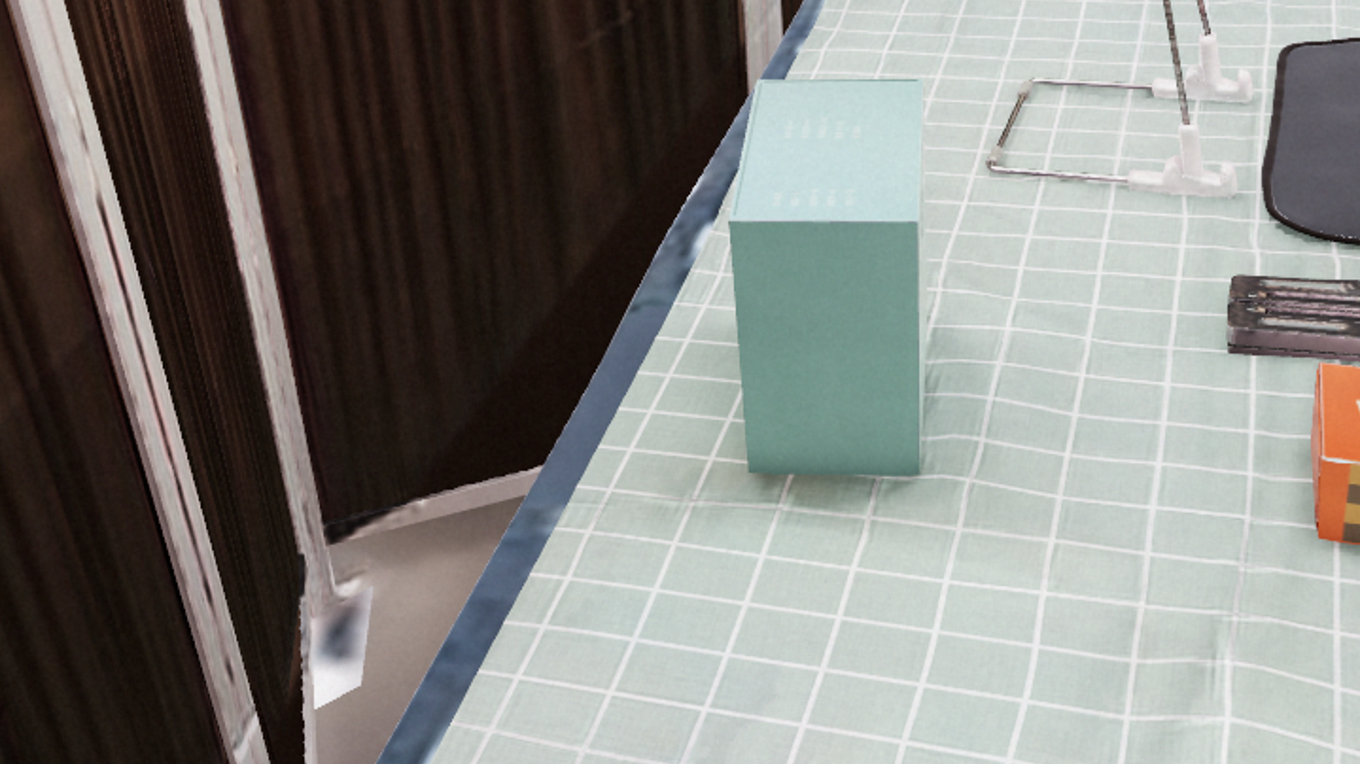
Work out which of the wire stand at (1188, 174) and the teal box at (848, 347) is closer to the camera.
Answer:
The teal box.
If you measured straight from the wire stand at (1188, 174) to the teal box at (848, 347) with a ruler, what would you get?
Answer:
0.378 meters.
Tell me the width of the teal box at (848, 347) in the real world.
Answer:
0.101 meters.
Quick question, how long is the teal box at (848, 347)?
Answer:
0.223 meters.
